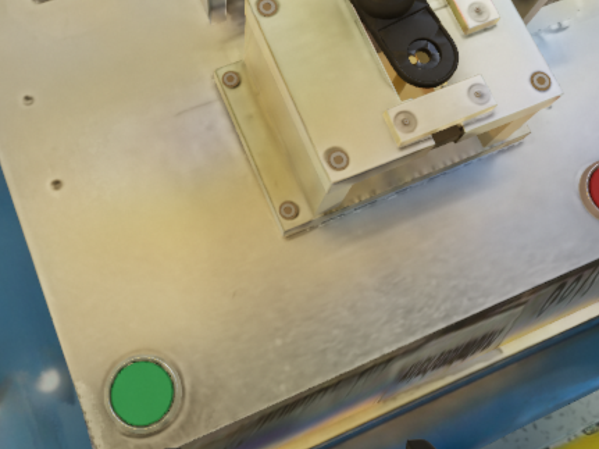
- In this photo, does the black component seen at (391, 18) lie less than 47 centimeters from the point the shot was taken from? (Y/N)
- Y
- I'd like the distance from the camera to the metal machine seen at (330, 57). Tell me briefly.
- The metal machine seen at (330, 57) sits about 24.7 centimeters away.
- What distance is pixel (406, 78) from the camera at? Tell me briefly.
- Roughly 24.4 centimeters from the viewpoint.
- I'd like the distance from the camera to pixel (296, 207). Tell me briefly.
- Roughly 28.7 centimeters.
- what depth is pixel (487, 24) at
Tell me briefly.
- Pixel (487, 24) sits about 25.2 centimeters away.
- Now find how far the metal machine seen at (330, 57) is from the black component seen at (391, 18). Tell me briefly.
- 2.7 centimeters or so.
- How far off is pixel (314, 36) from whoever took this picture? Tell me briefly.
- I'd say 24.8 centimeters.
